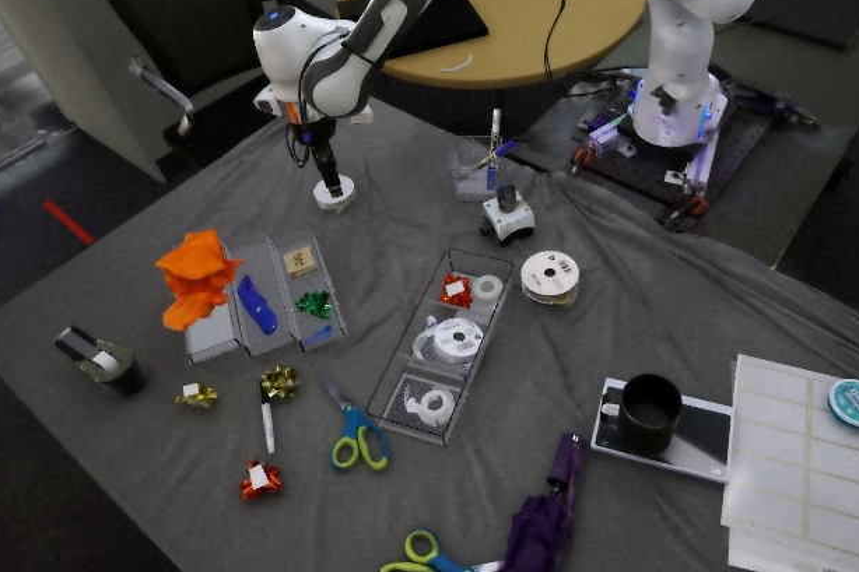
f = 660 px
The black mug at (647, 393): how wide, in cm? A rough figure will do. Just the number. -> 11
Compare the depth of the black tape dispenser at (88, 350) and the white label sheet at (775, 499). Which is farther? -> black tape dispenser
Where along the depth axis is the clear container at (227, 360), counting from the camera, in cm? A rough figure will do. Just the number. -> 105
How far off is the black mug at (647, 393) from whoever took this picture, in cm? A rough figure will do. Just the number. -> 95
